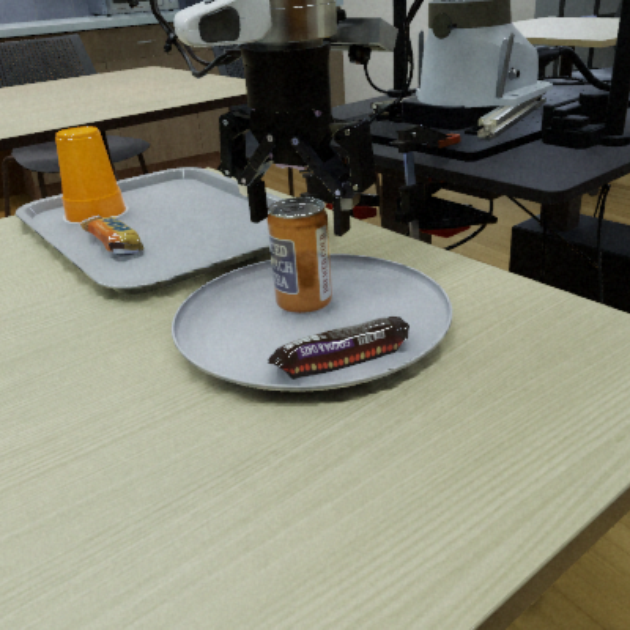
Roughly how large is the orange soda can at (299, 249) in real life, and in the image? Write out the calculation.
Physical span ≈ 11.5 cm
Endpoints: (295, 197), (306, 314)
Apparent span = √((306 - 295)² + (314 - 197)²) = 118 px
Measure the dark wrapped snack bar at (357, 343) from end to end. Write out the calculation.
Physical span ≈ 12.3 cm
Endpoints: (274, 365), (407, 331)
Apparent span = √((407 - 274)² + (365 - 331)²) = 137 px
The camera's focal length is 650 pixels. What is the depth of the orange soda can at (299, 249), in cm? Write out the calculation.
Depth = focal length × physical span / apparent span = 650 × 11.5 / 118 = 63.3 cm
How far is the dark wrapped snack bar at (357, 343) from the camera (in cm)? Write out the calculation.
Depth = focal length × physical span / apparent span = 650 × 12.3 / 137 = 58.4 cm
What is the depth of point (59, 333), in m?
0.65
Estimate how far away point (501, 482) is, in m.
0.43
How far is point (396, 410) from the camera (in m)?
0.51
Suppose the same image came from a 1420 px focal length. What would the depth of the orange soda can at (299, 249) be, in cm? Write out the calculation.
Depth = focal length × physical span / apparent span = 1420 × 11.5 / 118 = 138.4 cm
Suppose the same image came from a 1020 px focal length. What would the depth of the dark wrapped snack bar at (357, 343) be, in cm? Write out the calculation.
Depth = focal length × physical span / apparent span = 1020 × 12.3 / 137 = 91.6 cm
